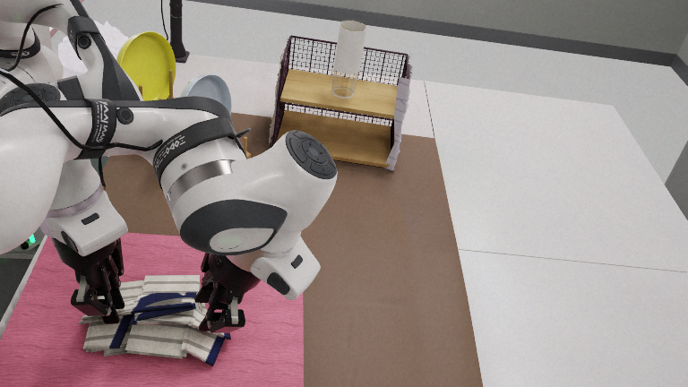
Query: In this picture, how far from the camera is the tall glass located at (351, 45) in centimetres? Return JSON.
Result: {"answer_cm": 154.0}
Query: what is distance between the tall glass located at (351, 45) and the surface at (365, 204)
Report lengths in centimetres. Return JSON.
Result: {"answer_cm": 37.1}
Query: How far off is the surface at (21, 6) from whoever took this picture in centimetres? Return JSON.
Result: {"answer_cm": 89.4}
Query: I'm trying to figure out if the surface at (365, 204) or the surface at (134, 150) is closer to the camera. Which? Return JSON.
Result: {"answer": "surface at (134, 150)"}
